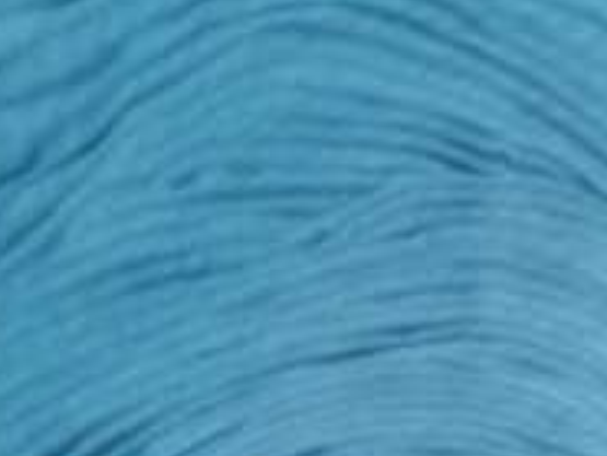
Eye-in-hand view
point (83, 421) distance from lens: 133 millimetres
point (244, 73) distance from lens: 118 millimetres
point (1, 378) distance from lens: 117 millimetres
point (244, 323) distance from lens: 149 millimetres
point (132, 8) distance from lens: 104 millimetres
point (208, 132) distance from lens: 121 millimetres
